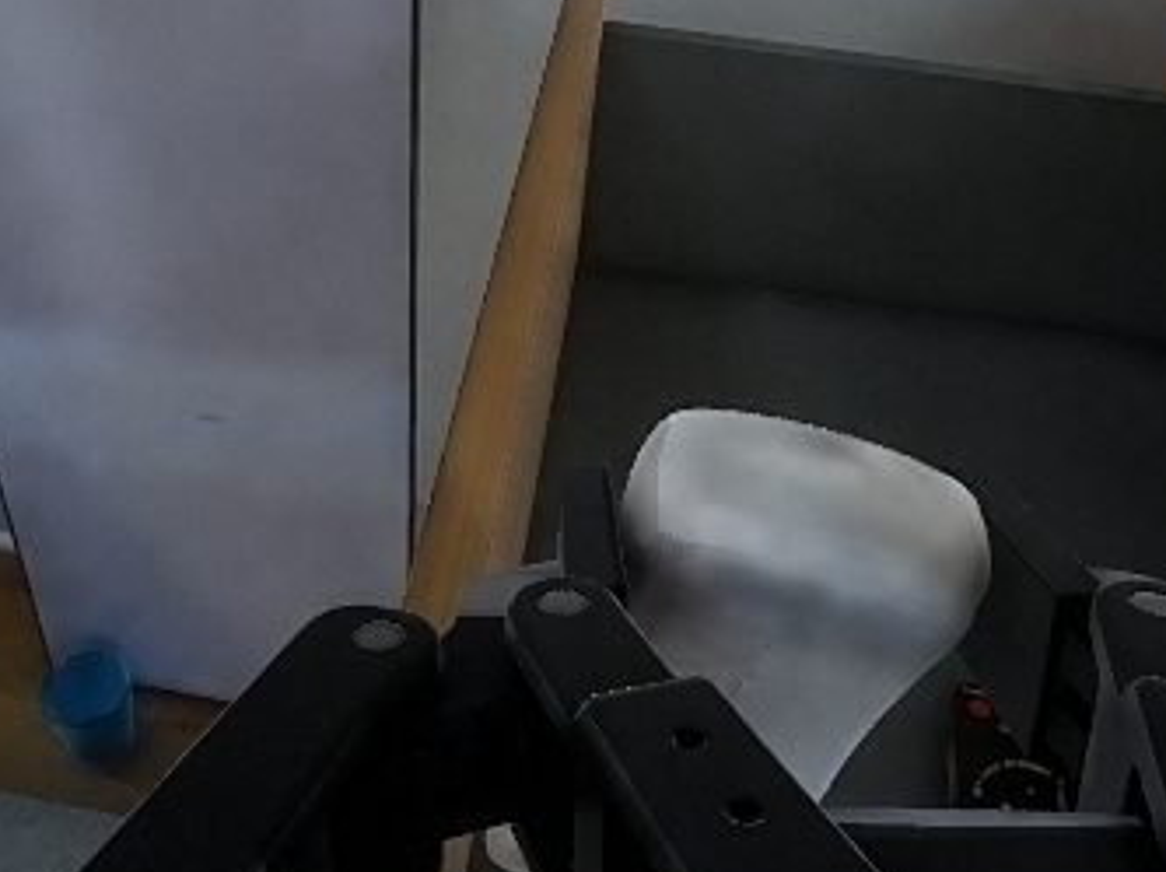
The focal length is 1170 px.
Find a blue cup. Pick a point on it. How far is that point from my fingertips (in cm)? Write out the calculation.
Where the fingertips would meet: pixel (765, 526), depth: about 16.8 cm
Blue cup: pixel (89, 705), depth: about 104.8 cm
Ahead = object depth - fingertip depth = 104.8 - 16.8 = 88.0 cm
Right of the fingertips: about -44.1 cm
Down from the fingertips: about 28.3 cm
Straight-line distance = sqrt(ahead^2 + right^2 + down^2) = sqrt(88.0^2 + (-44.1)^2 + 28.3^2) = 102.4 cm
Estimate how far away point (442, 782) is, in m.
0.115
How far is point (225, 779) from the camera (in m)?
0.091
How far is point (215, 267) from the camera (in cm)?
77.6
